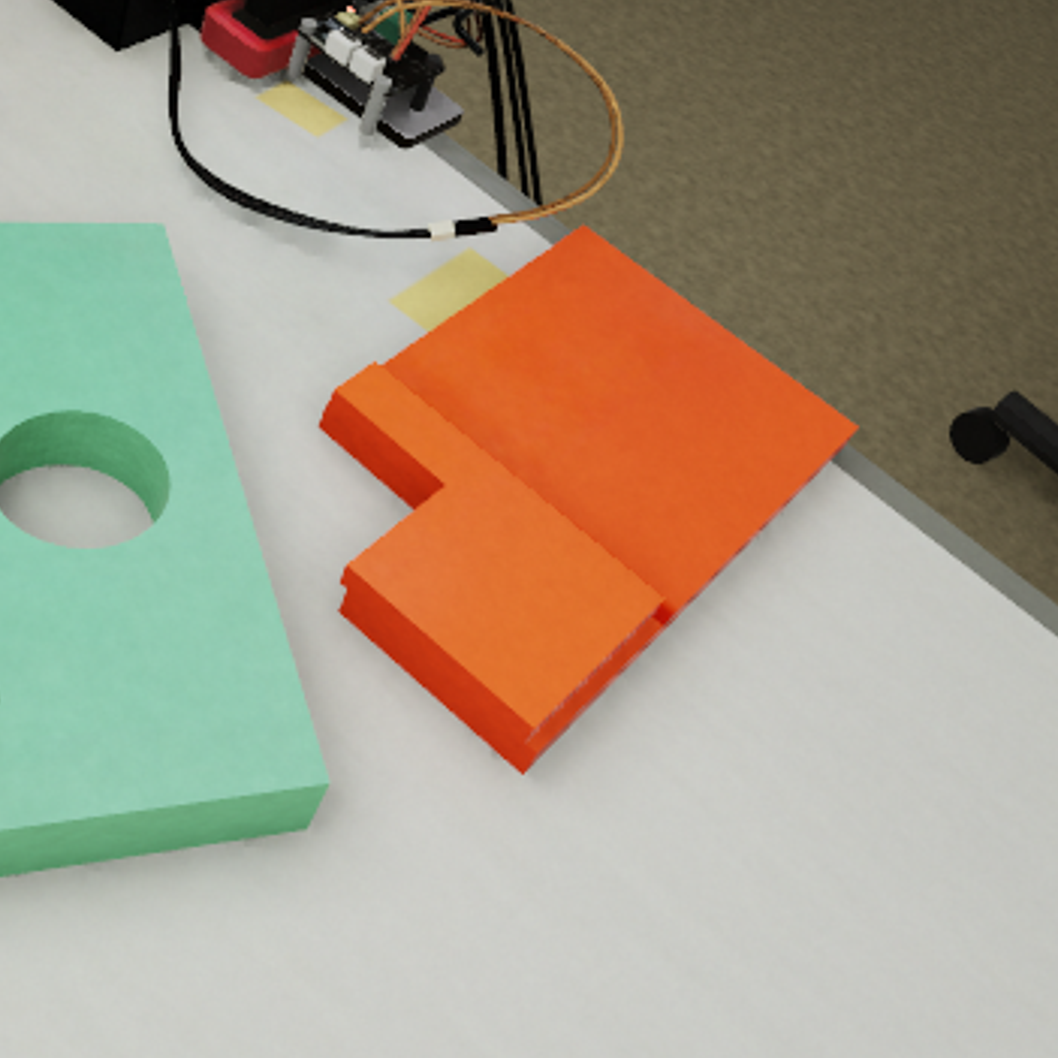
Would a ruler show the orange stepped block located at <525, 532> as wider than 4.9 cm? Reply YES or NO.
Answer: YES
